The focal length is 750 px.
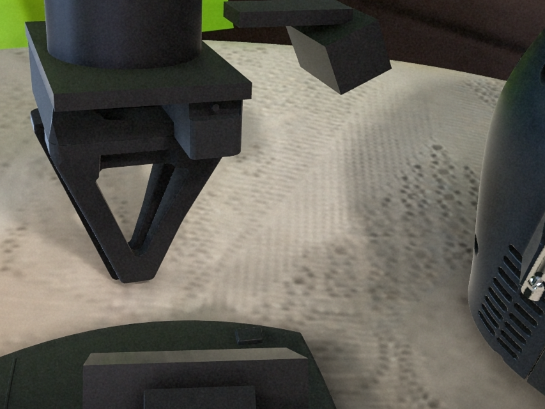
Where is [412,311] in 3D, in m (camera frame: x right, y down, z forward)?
(0.062, 0.048, 0.337)

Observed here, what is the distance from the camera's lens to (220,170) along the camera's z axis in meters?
0.390

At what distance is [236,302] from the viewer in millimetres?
330

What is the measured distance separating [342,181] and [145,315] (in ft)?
0.432

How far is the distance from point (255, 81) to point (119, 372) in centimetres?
32.9

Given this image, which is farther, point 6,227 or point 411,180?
point 411,180

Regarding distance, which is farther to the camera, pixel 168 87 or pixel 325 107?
pixel 325 107

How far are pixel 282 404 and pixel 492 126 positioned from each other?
0.636 feet

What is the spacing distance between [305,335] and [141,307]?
0.233 feet

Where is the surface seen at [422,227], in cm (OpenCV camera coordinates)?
(7.5, 1.2, 37.6)

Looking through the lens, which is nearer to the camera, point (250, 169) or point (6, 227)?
point (6, 227)

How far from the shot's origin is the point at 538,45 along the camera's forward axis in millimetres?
287

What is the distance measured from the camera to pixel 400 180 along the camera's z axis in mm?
399

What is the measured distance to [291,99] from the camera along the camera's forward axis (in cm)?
44.1

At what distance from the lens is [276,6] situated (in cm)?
29.8

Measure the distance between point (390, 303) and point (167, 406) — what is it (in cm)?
21.8

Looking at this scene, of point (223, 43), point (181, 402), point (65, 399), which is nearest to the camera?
point (181, 402)

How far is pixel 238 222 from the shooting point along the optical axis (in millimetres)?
365

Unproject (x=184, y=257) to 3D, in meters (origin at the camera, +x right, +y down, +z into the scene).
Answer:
(-0.040, 0.024, 0.345)

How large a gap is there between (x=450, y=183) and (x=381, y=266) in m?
0.076

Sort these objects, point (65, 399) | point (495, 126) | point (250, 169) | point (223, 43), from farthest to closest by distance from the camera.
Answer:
point (223, 43) → point (250, 169) → point (495, 126) → point (65, 399)

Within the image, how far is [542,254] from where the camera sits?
0.251m

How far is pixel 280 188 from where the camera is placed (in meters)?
0.385
